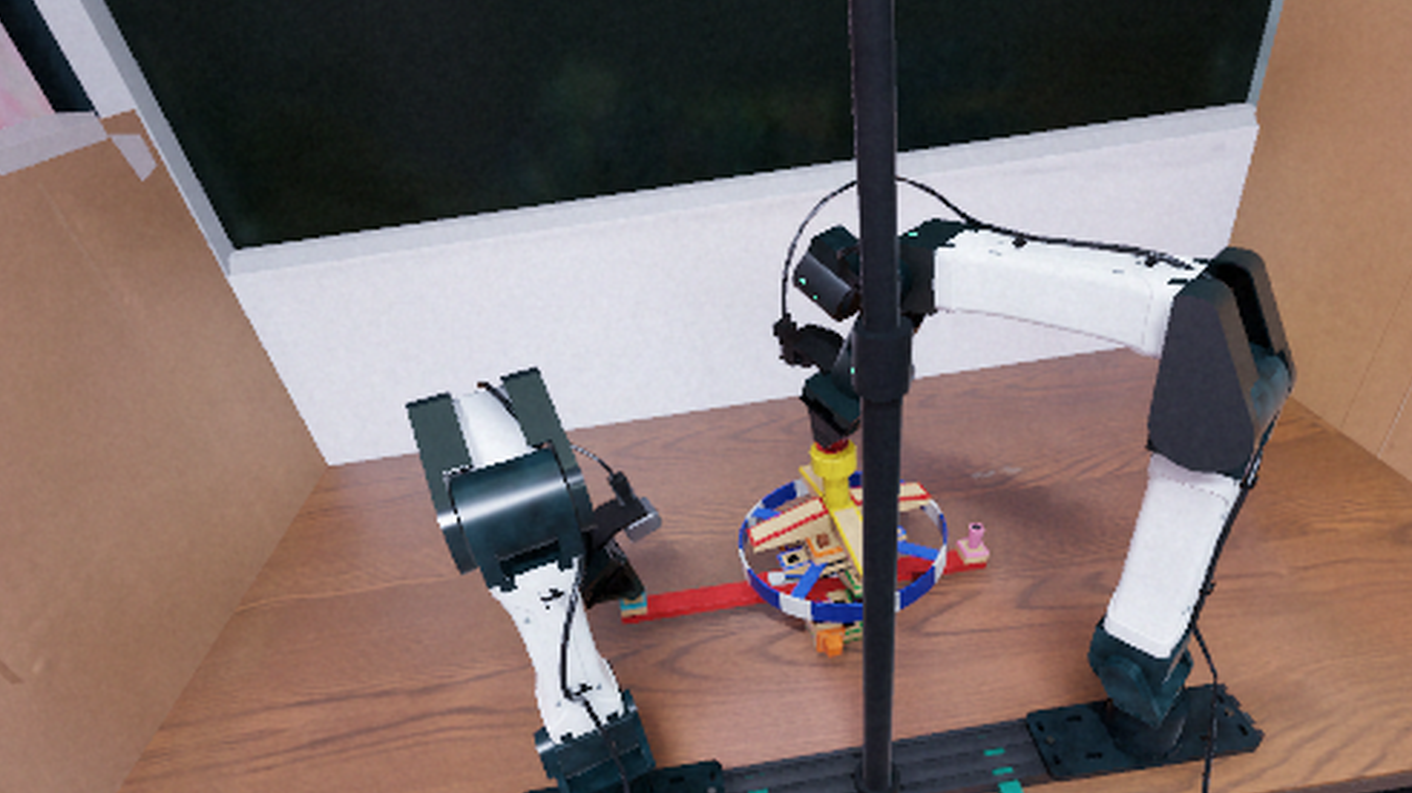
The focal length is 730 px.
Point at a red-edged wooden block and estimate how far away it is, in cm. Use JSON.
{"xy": [800, 530], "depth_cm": 86.0}
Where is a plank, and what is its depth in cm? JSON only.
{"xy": [691, 604], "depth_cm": 89.4}
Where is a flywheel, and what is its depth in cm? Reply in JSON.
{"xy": [846, 610], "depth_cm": 79.4}
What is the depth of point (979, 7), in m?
1.08
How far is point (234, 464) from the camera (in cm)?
110.7
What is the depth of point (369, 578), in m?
1.08
